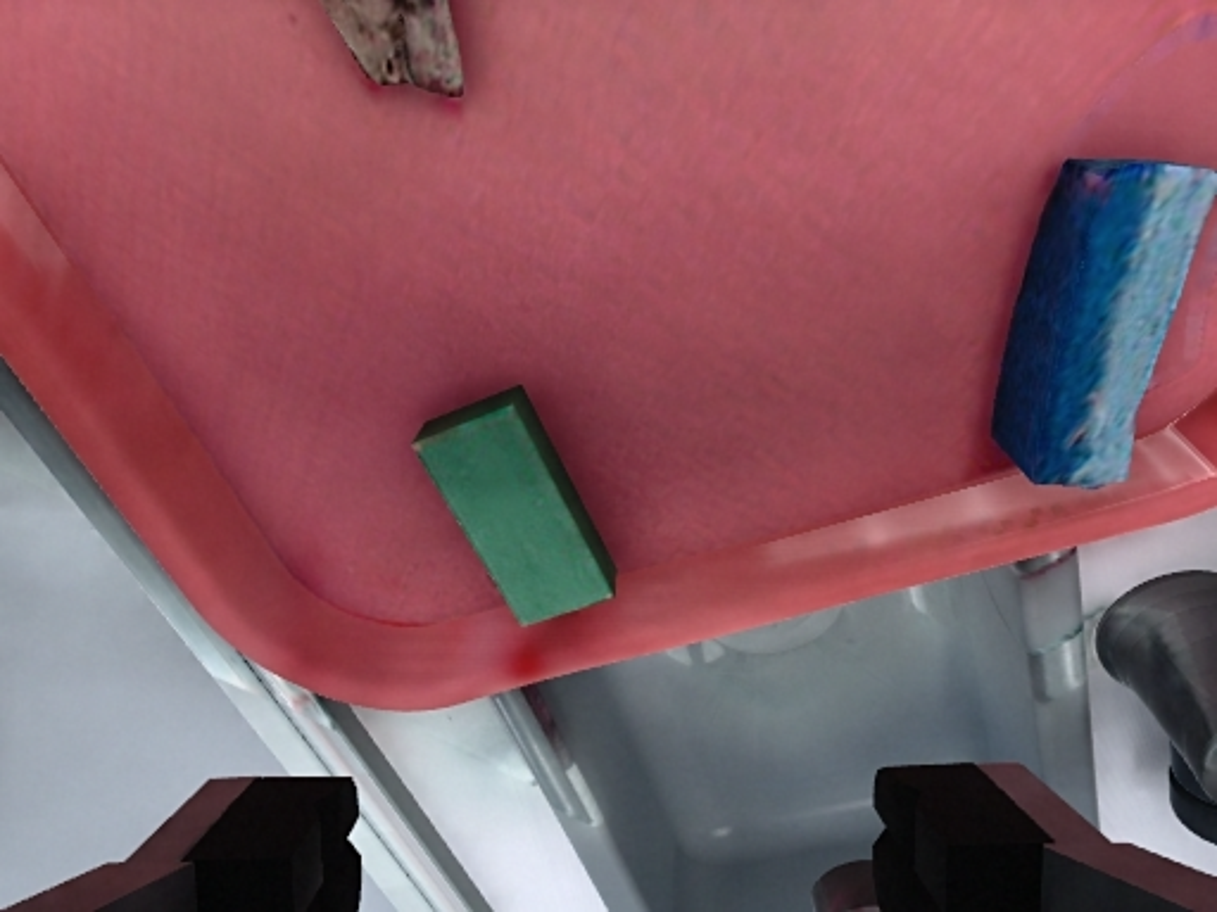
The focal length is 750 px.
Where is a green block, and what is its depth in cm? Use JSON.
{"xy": [497, 492], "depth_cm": 19.0}
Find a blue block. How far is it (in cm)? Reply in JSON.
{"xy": [1047, 412], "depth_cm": 16.5}
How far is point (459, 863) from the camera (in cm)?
29.3
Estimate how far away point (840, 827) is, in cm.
34.5
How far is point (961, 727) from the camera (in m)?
0.320
